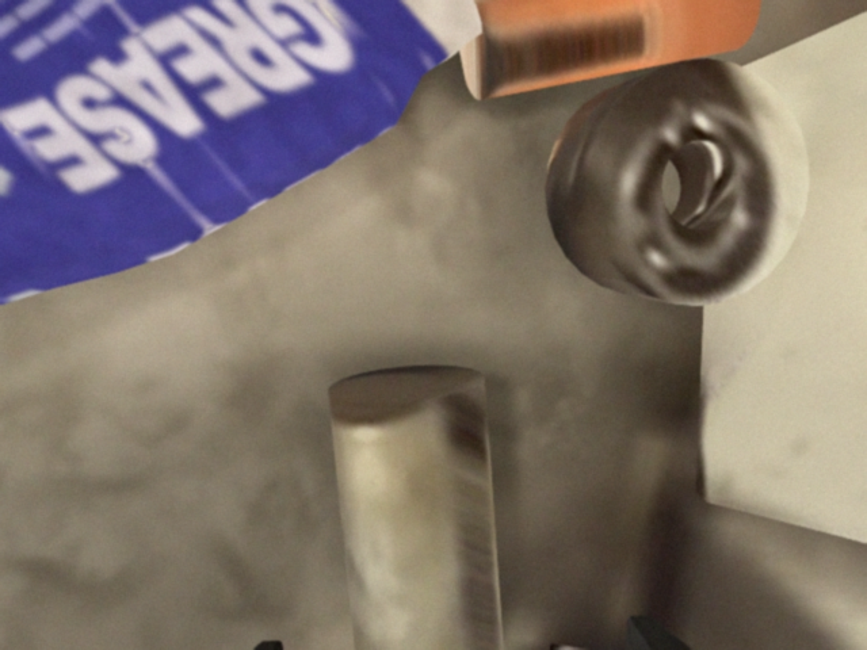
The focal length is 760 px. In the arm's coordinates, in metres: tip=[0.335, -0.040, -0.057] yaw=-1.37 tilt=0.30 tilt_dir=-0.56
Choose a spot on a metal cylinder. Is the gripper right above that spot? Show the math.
Metal cylinder: pixel (434, 599)
Where the gripper would land: (405, 550)
Offset right in the picture ≈ 0.005 m
Offset up in the picture ≈ -0.010 m
Picture right, in the arm's axes = (cos(yaw), sin(yaw)) = (cos(-1.37), sin(-1.37)) = (0.199, -0.980)
Picture up, in the arm's axes = (-sin(yaw), cos(yaw)) = (0.980, 0.199)
Move = offset right · picture right + offset up · picture up = 0.005 · (0.199, -0.980) + (-0.010) · (0.980, 0.199) = (-0.009, -0.007) m
Goal = tip + move = (0.335, -0.040) + (-0.009, -0.007) = (0.326, -0.047) m
Length of the move = √((-0.009)² + (-0.007)²) = 0.011 m
Lined up (within 0.02 m)? 0.011 < 0.02, so yes
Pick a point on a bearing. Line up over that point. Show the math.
Bearing: pixel (622, 171)
Where the gripper would land: (405, 550)
Offset right in the picture ≈ 0.048 m
Offset up in the picture ≈ 0.069 m
Picture right, in the arm's axes = (cos(yaw), sin(yaw)) = (cos(-1.37), sin(-1.37)) = (0.199, -0.980)
Picture up, in the arm's axes = (-sin(yaw), cos(yaw)) = (0.980, 0.199)
Move = offset right · picture right + offset up · picture up = 0.048 · (0.199, -0.980) + 0.069 · (0.980, 0.199) = (0.077, -0.033) m
Goal = tip + move = (0.335, -0.040) + (0.077, -0.033) = (0.412, -0.073) m
Length of the move = √(0.077² + (-0.033)²) = 0.084 m
Lined up already (within 0.02 m)? 0.084 ≥ 0.02, so no
